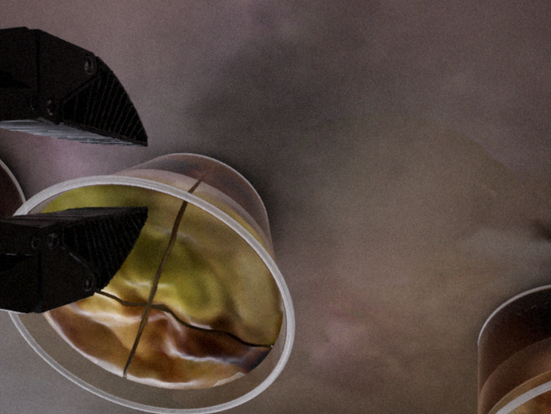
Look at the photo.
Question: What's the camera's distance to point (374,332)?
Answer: roughly 319 millimeters

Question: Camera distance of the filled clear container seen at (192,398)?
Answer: roughly 254 millimeters

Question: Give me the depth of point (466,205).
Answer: roughly 264 millimeters

